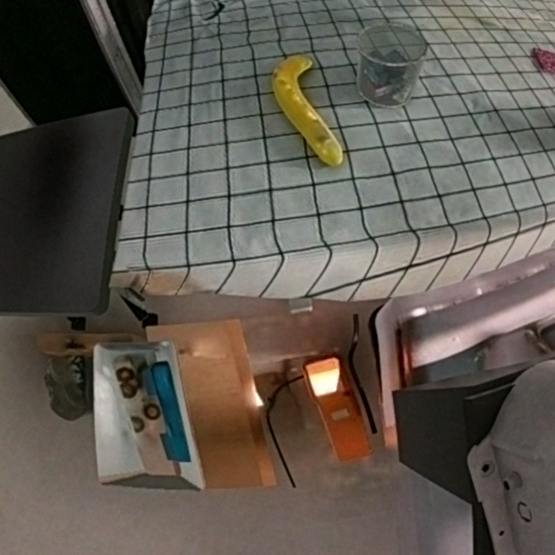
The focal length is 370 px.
**Depth reading at the orange case at (338, 415) (inches)?**
35.0 in

**Seen from the camera, which is farther off, the blue slab at (169, 403) or the yellow banana at (304, 116)?**
the blue slab

**Which is farther away in this picture, the spot at pixel (335, 374) or the white tub at (120, 449)?**
the spot at pixel (335, 374)

